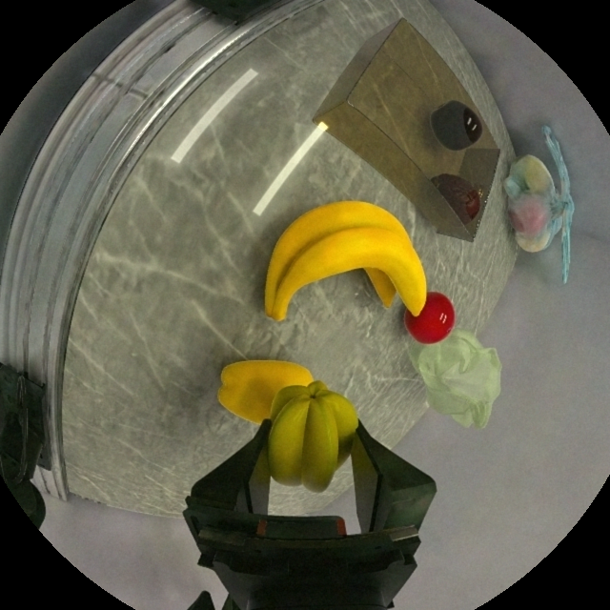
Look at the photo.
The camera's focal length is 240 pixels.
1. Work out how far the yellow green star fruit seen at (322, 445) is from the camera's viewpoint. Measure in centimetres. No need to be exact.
10 cm.
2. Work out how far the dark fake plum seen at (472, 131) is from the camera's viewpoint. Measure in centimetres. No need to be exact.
17 cm.
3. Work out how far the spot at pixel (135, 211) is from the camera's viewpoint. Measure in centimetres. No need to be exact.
15 cm.
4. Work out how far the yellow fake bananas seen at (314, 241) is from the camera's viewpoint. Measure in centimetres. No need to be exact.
17 cm.
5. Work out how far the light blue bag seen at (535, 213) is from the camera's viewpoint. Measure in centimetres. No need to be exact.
30 cm.
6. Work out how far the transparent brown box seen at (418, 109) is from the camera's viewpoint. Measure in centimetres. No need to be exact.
15 cm.
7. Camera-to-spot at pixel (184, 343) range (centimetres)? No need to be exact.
21 cm.
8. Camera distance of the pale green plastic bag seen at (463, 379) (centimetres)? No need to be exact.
34 cm.
